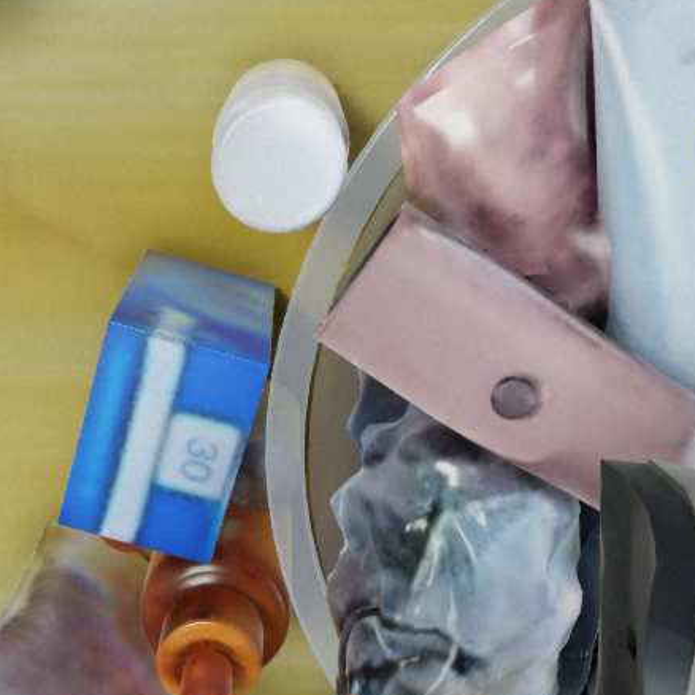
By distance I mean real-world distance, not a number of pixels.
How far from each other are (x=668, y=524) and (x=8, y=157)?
10.65 inches

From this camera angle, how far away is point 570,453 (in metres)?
0.243

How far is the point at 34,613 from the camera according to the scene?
0.288 meters

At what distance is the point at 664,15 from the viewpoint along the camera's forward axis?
0.238 meters

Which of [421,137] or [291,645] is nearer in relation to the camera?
[421,137]

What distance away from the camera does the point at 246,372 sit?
262 millimetres

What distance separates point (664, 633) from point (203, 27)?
265 millimetres

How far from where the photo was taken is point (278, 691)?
14.45 inches

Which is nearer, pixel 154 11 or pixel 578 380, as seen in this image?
pixel 578 380

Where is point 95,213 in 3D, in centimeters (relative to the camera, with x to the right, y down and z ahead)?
(-6.7, -3.6, 32.1)

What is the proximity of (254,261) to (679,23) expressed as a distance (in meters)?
0.131

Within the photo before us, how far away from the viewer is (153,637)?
289 millimetres

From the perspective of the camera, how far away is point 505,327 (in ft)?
0.771

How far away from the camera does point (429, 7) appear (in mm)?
310

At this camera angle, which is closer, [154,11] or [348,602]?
[348,602]

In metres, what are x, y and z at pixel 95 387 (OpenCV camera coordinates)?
(-0.055, 0.009, 0.261)

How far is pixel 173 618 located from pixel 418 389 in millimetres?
83
